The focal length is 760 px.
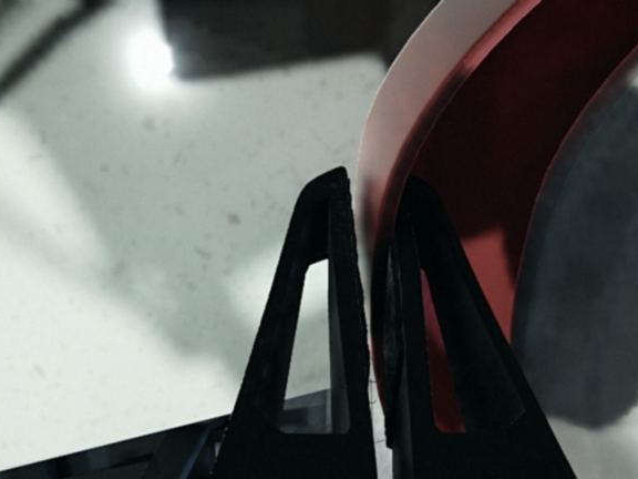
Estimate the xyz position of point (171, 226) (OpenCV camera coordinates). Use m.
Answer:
(-0.039, -0.003, 0.198)

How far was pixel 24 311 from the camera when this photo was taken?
0.20m

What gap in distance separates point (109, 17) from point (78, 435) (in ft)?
0.40

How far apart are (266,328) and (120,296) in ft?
0.41

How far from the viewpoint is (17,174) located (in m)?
0.18

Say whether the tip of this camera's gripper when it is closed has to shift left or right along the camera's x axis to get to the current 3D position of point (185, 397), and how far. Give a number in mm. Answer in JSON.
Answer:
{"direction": "left", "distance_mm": 48}

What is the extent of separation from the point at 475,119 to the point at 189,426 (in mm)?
959

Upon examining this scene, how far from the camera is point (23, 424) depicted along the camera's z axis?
0.703ft

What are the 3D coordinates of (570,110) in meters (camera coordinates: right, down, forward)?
(0.046, -0.024, 0.141)

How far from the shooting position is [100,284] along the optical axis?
20.0 centimetres

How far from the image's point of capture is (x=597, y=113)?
0.10m

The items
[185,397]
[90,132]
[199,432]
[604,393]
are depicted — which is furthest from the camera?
[199,432]

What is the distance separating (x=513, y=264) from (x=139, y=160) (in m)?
0.09

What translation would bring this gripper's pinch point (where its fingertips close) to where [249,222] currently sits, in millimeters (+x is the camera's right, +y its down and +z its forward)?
(-27, 3, 79)

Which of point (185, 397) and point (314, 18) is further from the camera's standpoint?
point (185, 397)

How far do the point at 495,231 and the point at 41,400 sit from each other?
0.14 m

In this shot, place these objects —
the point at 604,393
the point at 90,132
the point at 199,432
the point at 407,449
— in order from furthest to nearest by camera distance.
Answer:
1. the point at 199,432
2. the point at 90,132
3. the point at 604,393
4. the point at 407,449

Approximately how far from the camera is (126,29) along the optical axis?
172 millimetres

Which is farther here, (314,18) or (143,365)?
(143,365)

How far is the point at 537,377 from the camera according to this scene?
11.5 cm

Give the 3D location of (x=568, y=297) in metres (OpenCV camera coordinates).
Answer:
(0.035, 0.008, 0.106)

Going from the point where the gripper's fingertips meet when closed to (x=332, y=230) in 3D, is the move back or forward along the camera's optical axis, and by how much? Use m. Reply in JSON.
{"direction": "back", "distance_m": 0.020}

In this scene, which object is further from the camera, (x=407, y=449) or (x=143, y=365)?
(x=143, y=365)

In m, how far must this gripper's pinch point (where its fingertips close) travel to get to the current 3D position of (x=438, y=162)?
0.02

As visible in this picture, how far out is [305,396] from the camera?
1.03 meters

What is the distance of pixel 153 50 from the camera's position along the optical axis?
176 millimetres

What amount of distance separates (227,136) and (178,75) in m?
0.02
